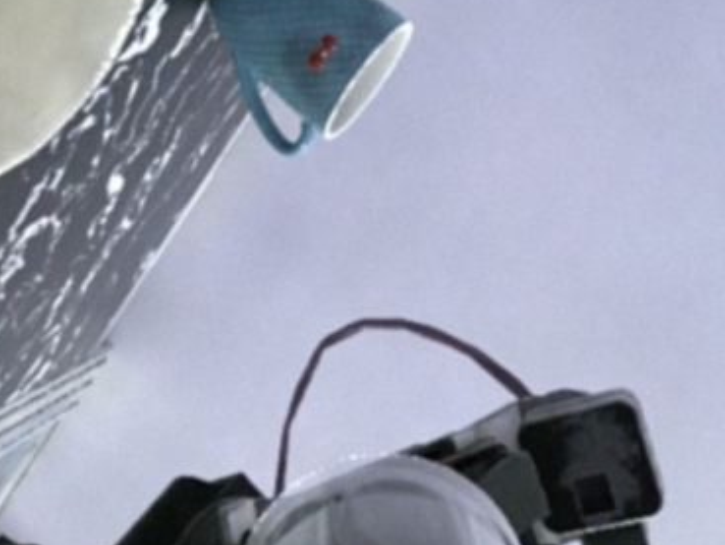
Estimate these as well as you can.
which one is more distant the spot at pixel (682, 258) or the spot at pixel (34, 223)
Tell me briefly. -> The spot at pixel (682, 258) is deeper.
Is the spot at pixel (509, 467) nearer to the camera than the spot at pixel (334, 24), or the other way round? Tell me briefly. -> The spot at pixel (509, 467) is nearer.
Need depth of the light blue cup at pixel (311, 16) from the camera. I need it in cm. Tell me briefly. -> 52.3 cm.
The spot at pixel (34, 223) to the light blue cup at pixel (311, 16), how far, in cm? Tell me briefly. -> Straight line: 20.6 cm.
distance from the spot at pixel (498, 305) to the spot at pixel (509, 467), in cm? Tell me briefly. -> Somewhere around 57.1 cm.
